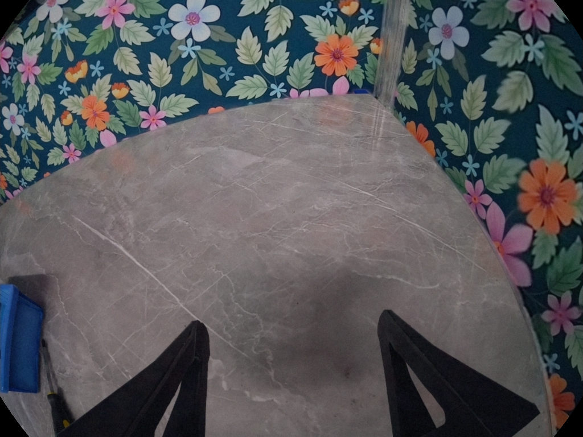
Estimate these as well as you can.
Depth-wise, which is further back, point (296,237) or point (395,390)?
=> Point (296,237).
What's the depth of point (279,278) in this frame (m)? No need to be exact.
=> Approx. 0.20 meters.
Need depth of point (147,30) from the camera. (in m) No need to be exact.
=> Approx. 0.25 meters.
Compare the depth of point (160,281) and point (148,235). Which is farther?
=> Point (148,235).
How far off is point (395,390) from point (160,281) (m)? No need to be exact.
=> Approx. 0.21 meters.
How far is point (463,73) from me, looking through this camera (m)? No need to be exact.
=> Approx. 0.23 meters.
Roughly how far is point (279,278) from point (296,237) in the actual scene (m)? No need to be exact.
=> Approx. 0.04 meters.
